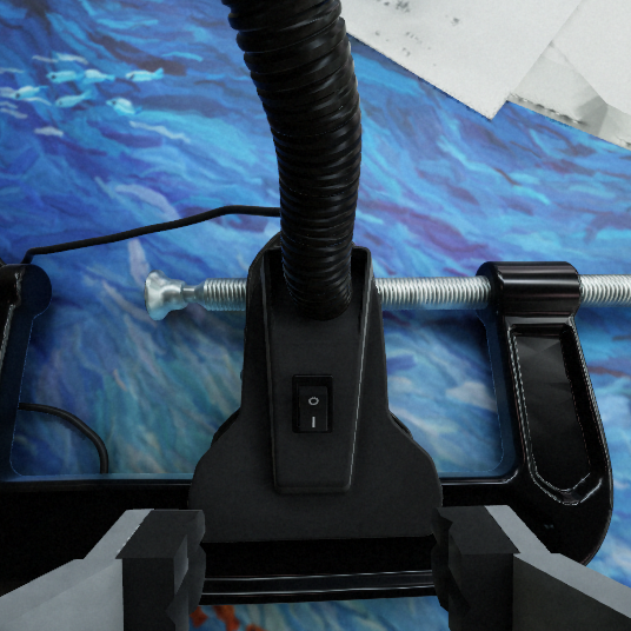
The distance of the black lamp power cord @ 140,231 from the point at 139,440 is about 10.0 cm.
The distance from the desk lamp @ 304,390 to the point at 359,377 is 2.0 cm.
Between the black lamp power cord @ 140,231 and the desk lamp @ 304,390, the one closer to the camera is the desk lamp.
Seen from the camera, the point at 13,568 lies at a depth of 15.9 cm.
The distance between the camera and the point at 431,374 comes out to 20.3 cm.
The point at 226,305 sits 19.0 cm from the camera.
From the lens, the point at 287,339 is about 13.7 cm away.
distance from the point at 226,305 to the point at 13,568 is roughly 13.0 cm
